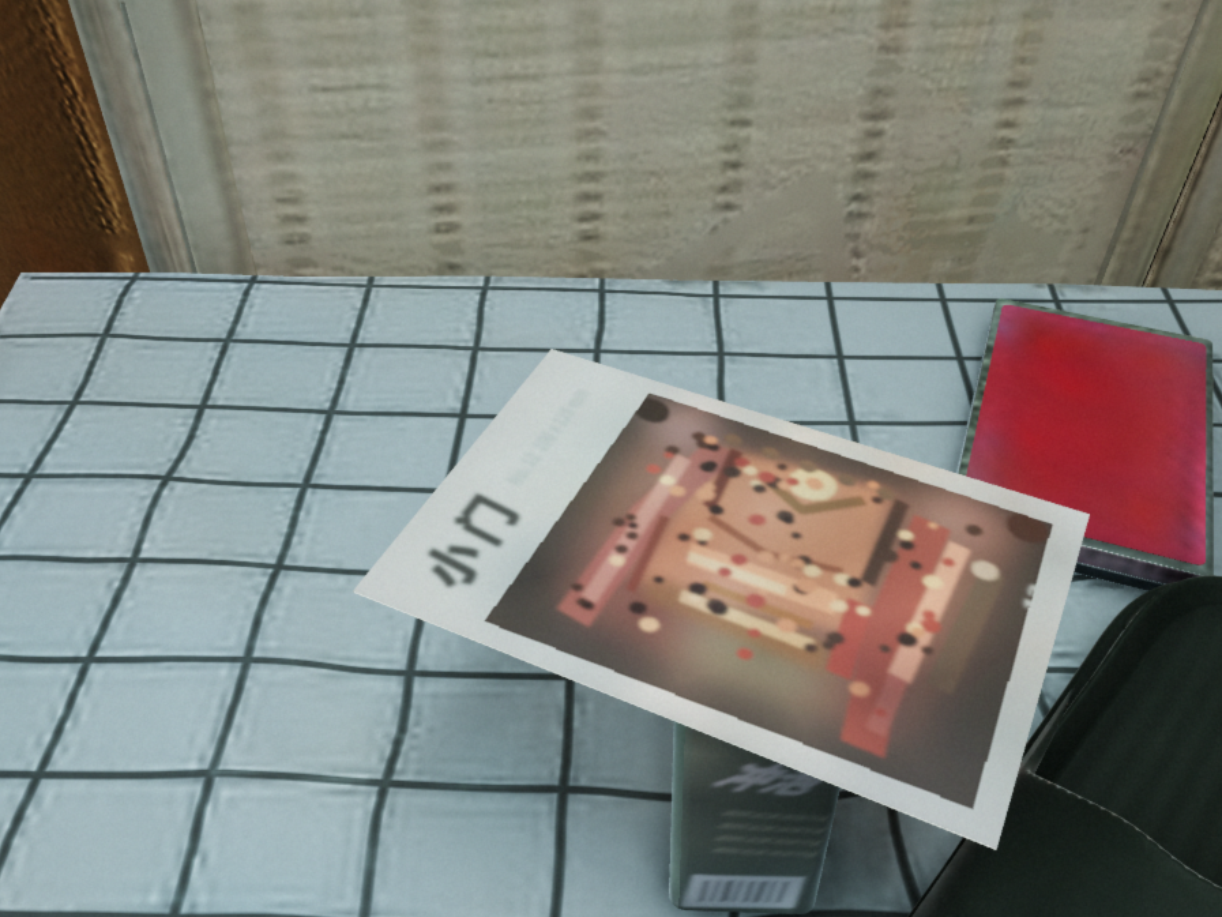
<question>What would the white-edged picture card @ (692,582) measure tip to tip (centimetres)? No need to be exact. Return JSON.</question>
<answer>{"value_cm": 14}</answer>
